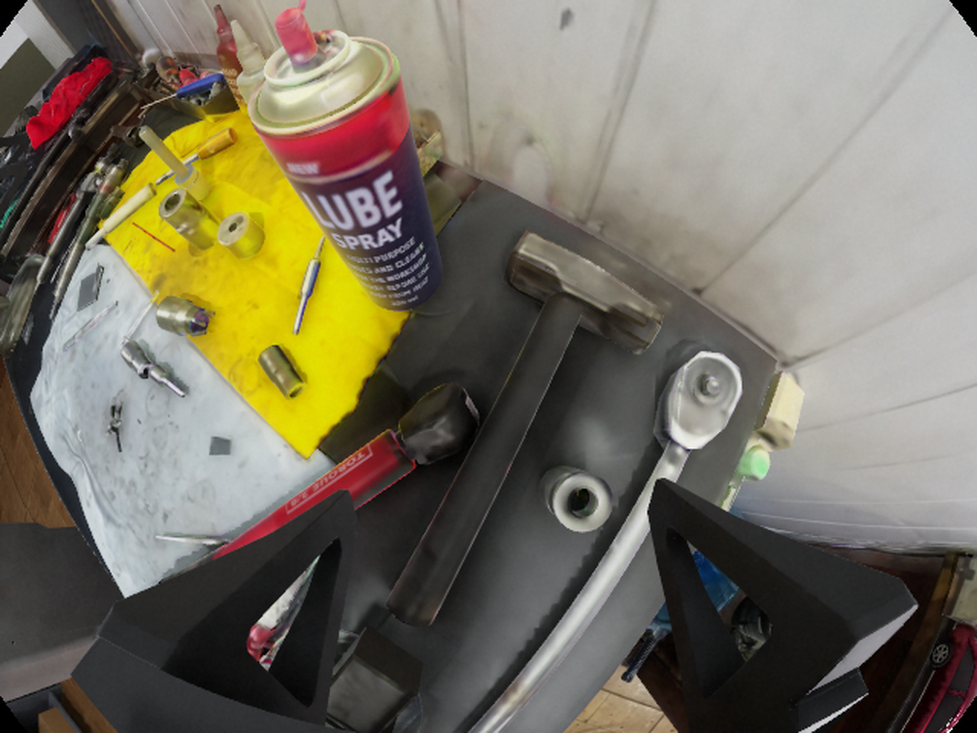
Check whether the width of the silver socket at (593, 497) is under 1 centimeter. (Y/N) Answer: N
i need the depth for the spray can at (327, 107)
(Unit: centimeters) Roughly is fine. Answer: The spray can at (327, 107) is at a depth of 10 centimeters.
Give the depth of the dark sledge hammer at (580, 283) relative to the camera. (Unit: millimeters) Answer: The estimated depth of the dark sledge hammer at (580, 283) from the camera is 228 millimeters.
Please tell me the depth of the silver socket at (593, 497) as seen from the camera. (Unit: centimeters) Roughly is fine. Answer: In camera coordinates, the silver socket at (593, 497) has a depth of 20 centimeters.
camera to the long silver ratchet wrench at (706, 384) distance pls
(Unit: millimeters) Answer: The depth of the long silver ratchet wrench at (706, 384) is 222 millimeters.
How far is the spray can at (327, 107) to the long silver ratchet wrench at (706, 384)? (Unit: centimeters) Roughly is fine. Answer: Measured point to point, the spray can at (327, 107) and the long silver ratchet wrench at (706, 384) are 24 centimeters apart.
